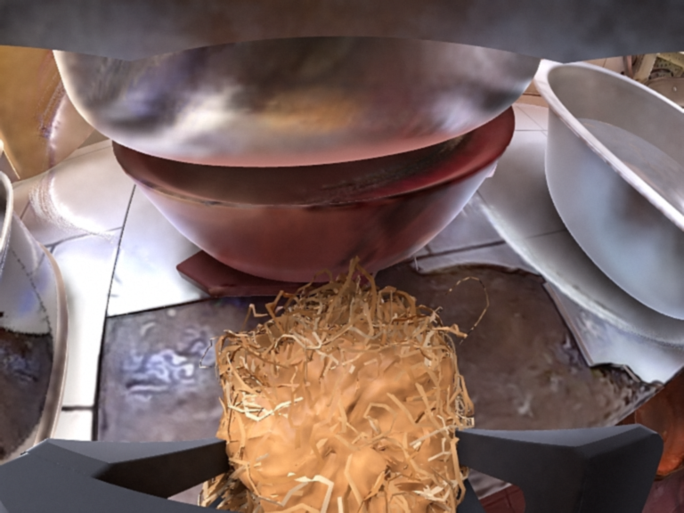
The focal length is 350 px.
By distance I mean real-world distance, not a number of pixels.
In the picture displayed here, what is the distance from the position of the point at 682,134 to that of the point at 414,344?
0.441 metres

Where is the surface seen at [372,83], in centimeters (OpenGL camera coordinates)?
(0.8, 4.6, -8.6)

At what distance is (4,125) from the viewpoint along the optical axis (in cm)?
24.9

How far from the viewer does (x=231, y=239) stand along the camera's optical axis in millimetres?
154

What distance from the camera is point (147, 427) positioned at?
0.160m

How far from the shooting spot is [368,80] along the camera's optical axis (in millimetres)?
86

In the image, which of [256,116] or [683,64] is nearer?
[256,116]

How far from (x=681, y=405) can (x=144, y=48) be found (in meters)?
1.069

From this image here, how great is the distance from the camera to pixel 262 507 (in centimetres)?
7.6

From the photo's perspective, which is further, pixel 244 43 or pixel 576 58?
pixel 244 43

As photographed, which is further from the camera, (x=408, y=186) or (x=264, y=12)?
(x=408, y=186)

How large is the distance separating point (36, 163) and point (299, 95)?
16.41 inches

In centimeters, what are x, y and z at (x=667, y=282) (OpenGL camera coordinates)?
(21.3, -1.7, -16.1)

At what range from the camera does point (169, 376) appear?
7.11 inches

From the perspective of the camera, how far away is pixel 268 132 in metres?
0.096

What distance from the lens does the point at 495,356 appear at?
0.191 metres

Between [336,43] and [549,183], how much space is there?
25.2 centimetres
